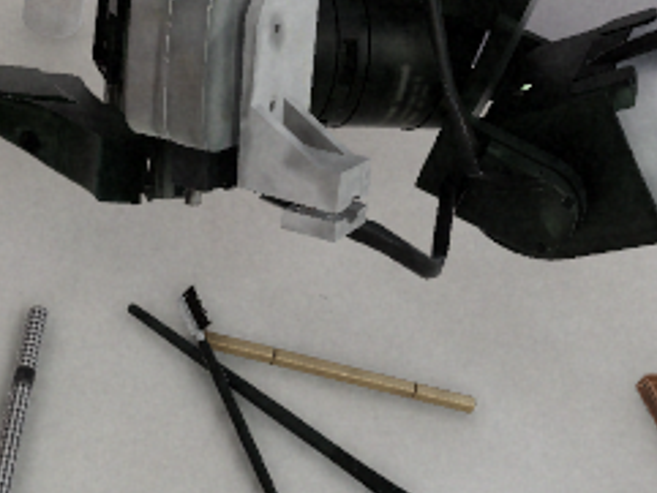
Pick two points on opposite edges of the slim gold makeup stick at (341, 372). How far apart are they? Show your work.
Physical span ≈ 14.9 cm
Endpoints: (207, 339), (474, 406)
Span in pixels = sqrt((474 - 207)^2 + (406 - 339)^2) = 275 px
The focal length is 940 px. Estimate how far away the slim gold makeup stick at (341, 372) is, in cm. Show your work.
Distance from the camera = focal length * physical span / span in pixels = 940 * 14.9 / 275 = 50.9 cm
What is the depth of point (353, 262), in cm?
57.1
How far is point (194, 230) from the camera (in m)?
0.553
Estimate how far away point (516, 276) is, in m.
0.606
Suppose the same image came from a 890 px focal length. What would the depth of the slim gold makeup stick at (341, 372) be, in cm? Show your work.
Distance from the camera = focal length * physical span / span in pixels = 890 * 14.9 / 275 = 48.2 cm
